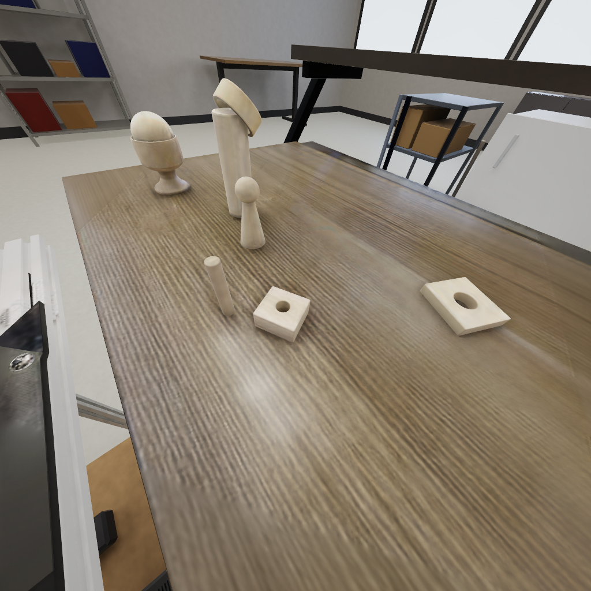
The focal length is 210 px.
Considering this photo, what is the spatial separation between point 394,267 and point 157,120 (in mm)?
288

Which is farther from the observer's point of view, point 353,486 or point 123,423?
point 123,423

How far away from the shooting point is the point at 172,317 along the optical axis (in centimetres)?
14.8

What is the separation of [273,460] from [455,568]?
8.0cm

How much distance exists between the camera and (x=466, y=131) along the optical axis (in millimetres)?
1296

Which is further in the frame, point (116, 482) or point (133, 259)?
point (116, 482)

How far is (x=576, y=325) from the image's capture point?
0.542 ft

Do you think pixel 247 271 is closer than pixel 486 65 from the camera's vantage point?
Yes

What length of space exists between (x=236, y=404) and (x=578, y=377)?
0.722 ft

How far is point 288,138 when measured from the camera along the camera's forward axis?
451 millimetres

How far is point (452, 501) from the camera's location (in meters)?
0.094

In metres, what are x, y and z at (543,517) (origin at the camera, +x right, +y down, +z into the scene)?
(0.111, 0.099, 0.092)

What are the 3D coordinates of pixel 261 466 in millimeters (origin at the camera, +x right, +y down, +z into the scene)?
(-16, 81, 98)

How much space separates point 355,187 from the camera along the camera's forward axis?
31.4cm

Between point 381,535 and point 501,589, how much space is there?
45mm

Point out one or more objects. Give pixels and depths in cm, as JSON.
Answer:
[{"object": "wooden egg cup", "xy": [160, 153], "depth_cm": 22.8}, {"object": "thin wooden pole", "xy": [218, 271], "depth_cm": 11.8}, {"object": "larger wooden block", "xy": [479, 321], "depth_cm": 15.0}, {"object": "small wooden block", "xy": [283, 310], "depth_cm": 15.3}, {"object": "wooden ring", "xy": [220, 97], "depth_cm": 16.3}]

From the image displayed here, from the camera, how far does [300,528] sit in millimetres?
86

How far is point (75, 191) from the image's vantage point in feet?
0.835
